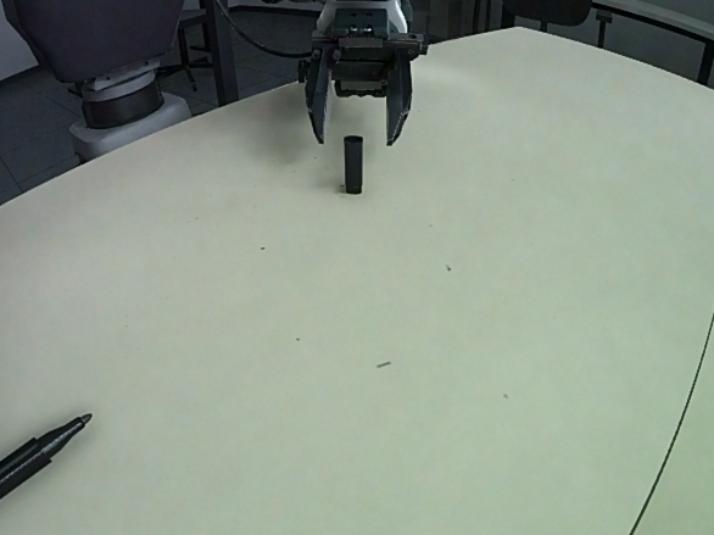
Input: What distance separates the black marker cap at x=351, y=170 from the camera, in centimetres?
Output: 26.3 cm.
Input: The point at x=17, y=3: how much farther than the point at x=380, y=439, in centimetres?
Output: 14.8 cm.
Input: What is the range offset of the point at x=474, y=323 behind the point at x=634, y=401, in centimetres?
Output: 3.4 cm.
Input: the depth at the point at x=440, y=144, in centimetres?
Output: 33.1 cm.
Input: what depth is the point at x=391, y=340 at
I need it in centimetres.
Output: 18.9 cm.
